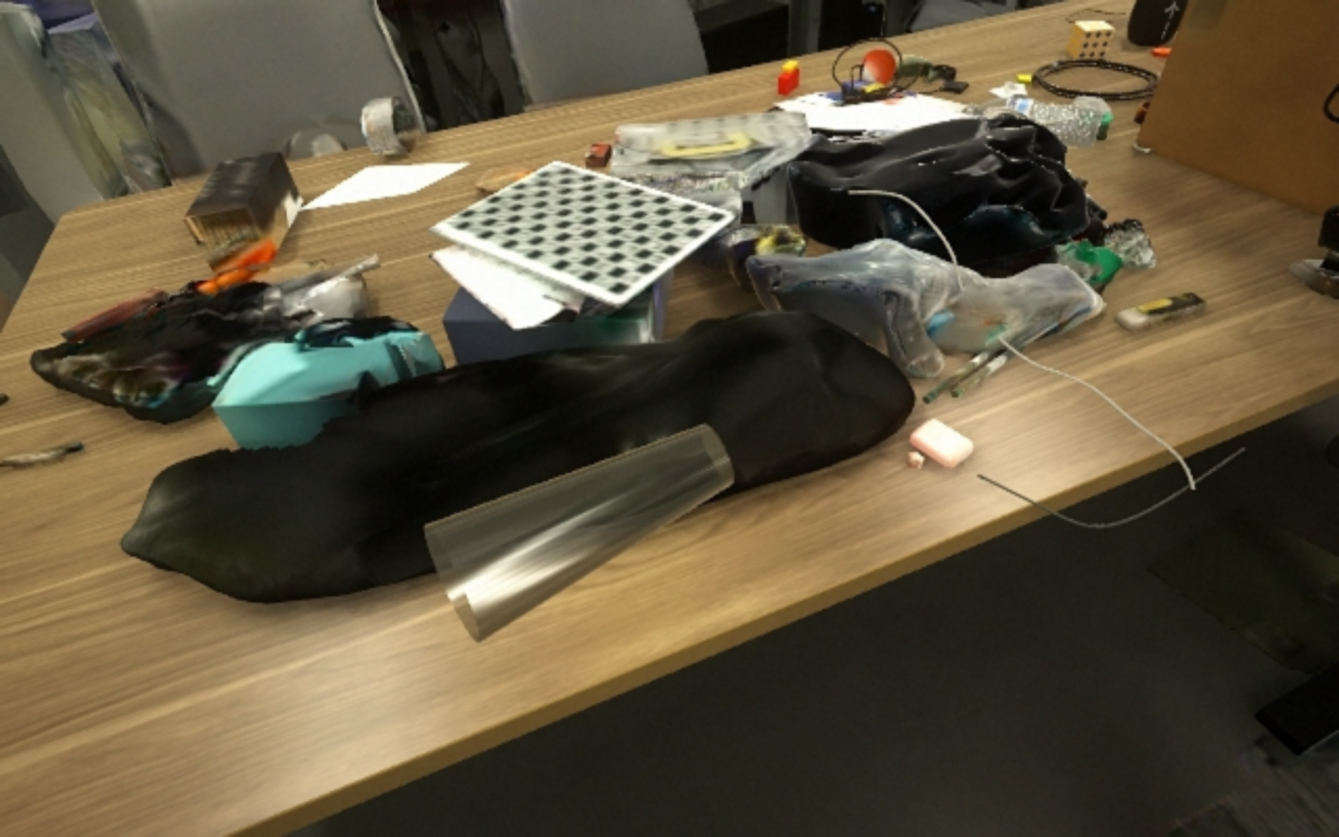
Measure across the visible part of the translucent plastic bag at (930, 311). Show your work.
Real size ≈ 35.2 cm
Edge pixels: (757, 295), (1077, 325)
Size in pixels = √((1077 - 757)² + (325 - 295)²) = 321 px
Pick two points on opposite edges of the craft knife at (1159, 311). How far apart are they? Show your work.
Real size ≈ 10.4 cm
Edge pixels: (1117, 324), (1200, 299)
Size in pixels = √((1200 - 1117)² + (324 - 299)²) = 87 px
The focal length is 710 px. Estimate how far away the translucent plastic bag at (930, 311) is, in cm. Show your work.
Distance from the camera = focal length × real size / size in pixels = 710 × 35.2 / 321 = 77.9 cm
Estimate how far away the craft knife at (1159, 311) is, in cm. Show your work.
Distance from the camera = focal length × real size / size in pixels = 710 × 10.4 / 87 = 84.9 cm
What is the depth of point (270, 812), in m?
0.481
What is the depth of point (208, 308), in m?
0.864
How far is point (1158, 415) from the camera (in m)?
0.699
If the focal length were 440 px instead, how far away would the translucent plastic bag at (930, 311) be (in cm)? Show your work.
Distance from the camera = focal length × real size / size in pixels = 440 × 35.2 / 321 = 48.2 cm
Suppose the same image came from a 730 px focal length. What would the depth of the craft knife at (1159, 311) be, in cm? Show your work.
Distance from the camera = focal length × real size / size in pixels = 730 × 10.4 / 87 = 87.3 cm
